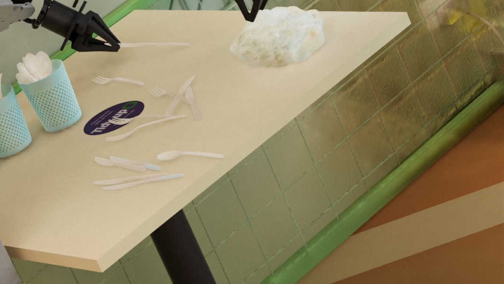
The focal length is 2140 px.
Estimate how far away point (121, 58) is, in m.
4.198
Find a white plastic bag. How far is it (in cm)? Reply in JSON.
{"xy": [282, 35], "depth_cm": 382.3}
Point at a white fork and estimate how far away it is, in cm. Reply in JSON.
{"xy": [129, 120], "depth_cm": 387.7}
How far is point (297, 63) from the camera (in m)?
3.807
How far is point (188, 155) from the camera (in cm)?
362.9
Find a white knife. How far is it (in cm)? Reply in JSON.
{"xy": [126, 44], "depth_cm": 412.6}
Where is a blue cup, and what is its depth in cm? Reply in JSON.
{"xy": [57, 99], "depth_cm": 394.6}
